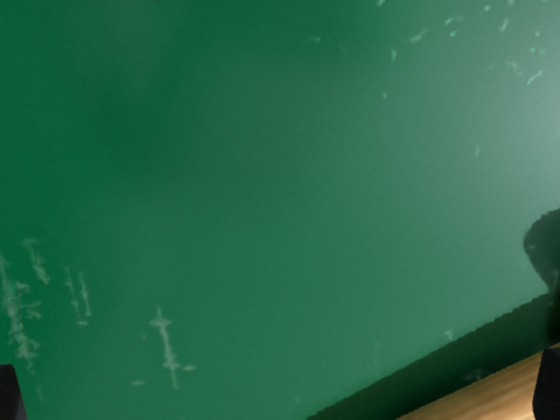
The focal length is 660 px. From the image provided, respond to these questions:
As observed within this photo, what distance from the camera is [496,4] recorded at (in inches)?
8.13

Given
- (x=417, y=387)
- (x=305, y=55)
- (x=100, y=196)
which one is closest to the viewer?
(x=305, y=55)

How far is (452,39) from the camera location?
212mm

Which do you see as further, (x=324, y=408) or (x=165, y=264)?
(x=324, y=408)

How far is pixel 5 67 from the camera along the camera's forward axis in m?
0.216

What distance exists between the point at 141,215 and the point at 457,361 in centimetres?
14.4

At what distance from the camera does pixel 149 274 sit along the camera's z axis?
0.253 meters

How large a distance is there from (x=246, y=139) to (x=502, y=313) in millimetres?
127

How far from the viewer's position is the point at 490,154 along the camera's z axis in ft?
0.757

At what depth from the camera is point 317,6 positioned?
0.678 feet

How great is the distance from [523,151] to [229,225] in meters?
0.109

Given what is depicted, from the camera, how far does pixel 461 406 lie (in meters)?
0.261

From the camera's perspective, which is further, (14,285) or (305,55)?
(14,285)

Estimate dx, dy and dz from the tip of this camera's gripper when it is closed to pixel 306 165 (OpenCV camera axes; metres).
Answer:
(0.009, -0.046, 0.118)

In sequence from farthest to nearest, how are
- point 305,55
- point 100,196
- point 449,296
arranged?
point 449,296 > point 100,196 > point 305,55

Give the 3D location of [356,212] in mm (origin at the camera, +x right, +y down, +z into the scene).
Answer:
(28, 1, 241)

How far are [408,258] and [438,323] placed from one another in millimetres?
35

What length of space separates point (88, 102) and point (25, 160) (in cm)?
3.2

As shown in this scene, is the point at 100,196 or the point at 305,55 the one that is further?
the point at 100,196

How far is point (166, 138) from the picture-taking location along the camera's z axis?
22.7 cm

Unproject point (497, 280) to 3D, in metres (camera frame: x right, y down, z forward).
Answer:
(0.086, 0.028, 0.256)

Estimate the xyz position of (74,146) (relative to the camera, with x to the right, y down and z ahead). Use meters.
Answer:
(-0.071, -0.022, 0.229)

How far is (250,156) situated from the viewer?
23.1 centimetres

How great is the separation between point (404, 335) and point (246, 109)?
115 millimetres

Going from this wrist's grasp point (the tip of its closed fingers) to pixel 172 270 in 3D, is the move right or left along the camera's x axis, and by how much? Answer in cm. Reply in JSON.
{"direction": "left", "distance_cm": 4.2}

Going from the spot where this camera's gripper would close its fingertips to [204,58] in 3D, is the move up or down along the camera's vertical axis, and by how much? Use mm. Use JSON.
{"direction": "up", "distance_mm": 79}

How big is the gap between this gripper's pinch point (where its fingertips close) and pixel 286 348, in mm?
159
